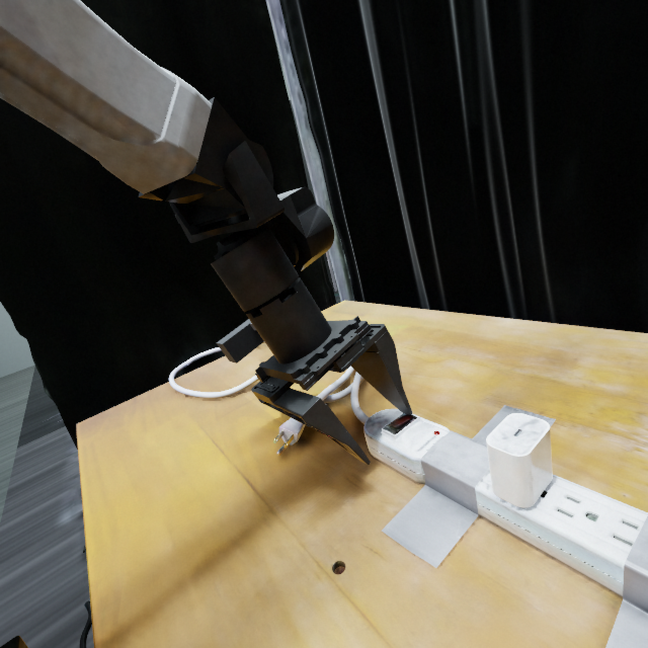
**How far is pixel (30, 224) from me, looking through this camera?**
About 551 millimeters

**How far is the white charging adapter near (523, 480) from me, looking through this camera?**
About 220 millimeters

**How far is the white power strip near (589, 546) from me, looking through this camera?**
About 200 millimeters

